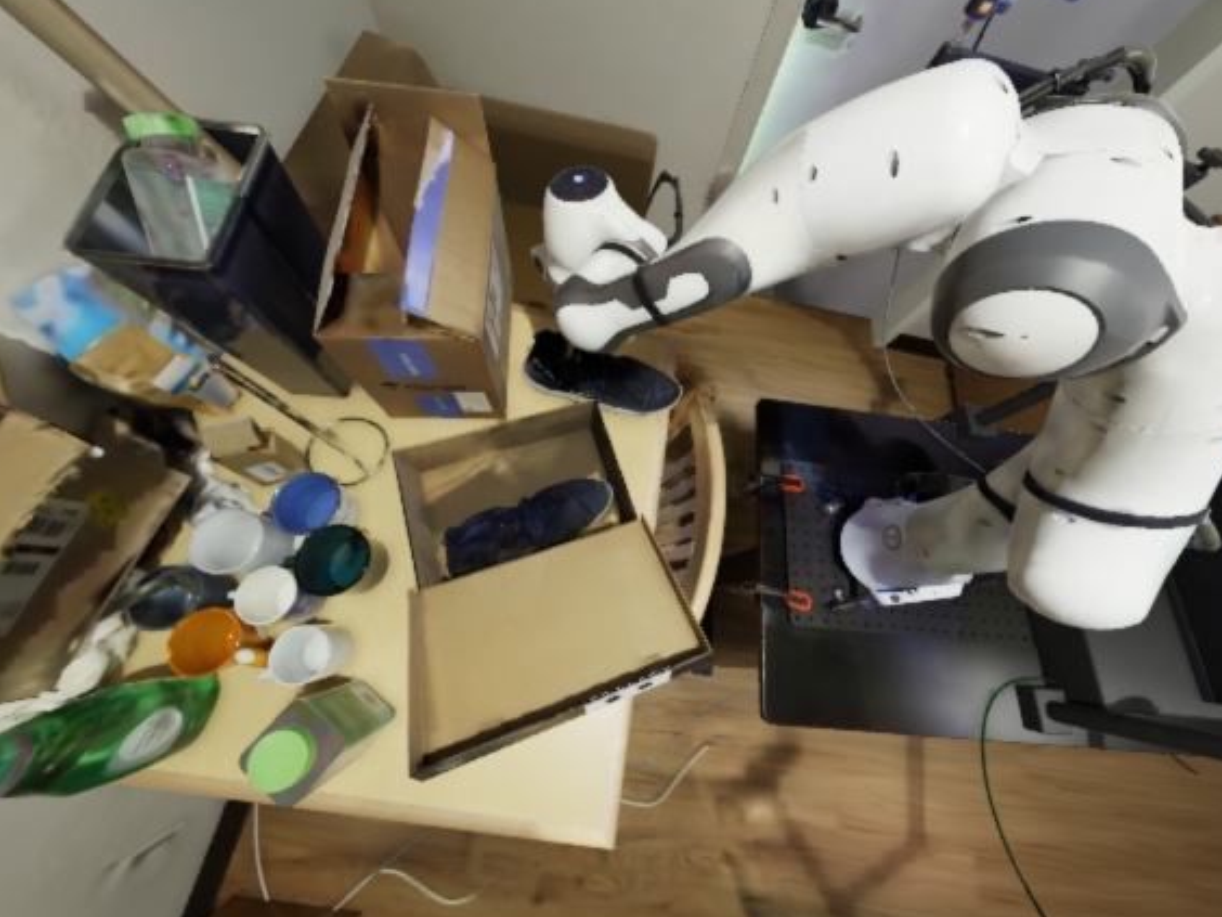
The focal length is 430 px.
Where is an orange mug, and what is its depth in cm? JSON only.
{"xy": [230, 647], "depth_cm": 64.9}
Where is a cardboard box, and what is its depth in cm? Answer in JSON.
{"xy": [410, 194], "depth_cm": 72.2}
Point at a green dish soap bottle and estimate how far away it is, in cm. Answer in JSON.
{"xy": [122, 735], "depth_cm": 49.3}
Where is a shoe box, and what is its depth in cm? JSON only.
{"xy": [553, 612], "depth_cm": 57.1}
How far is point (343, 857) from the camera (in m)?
1.178
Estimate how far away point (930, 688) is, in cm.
74.7
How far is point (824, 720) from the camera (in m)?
0.711
